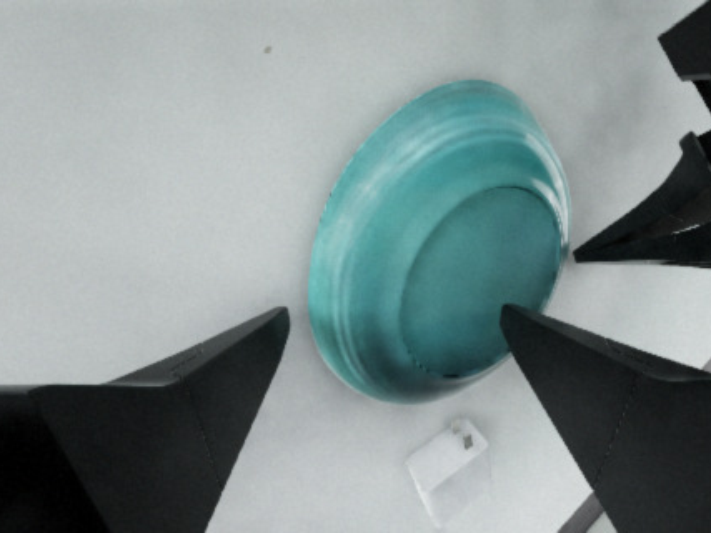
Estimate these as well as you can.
[request] What distance is the white charger at (x=460, y=462) from the camera at in m? Format: JSON
[reply] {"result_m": 0.181}
[request] How far off is the surface at (x=169, y=292) from whoever took this picture in m? Format: JSON
[reply] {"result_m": 0.105}
[request] What is the direct line distance between the surface at (x=144, y=162) and the white charger at (x=460, y=462) in m? Format: JSON
[reply] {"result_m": 0.242}
[request] Find the real distance, not the image one, between the surface at (x=628, y=239) and the surface at (x=220, y=532). Measure in m. Format: JSON
[reply] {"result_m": 0.289}
[request] Looking at this photo, what's the depth of the surface at (x=220, y=532) in m? Format: JSON
[reply] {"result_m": 0.156}
[request] What is the true 3D distance from the surface at (x=137, y=428) to the surface at (x=277, y=65) in m? Format: JSON
[reply] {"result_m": 0.106}
[request] Depth of the surface at (x=144, y=162) from the viewer in m? Format: JSON
[reply] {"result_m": 0.090}
